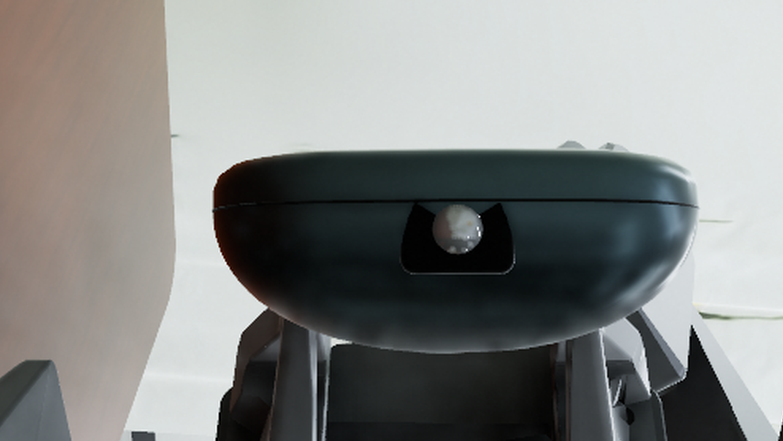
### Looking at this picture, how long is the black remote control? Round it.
About 4 cm

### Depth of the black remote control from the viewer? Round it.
About 10 cm

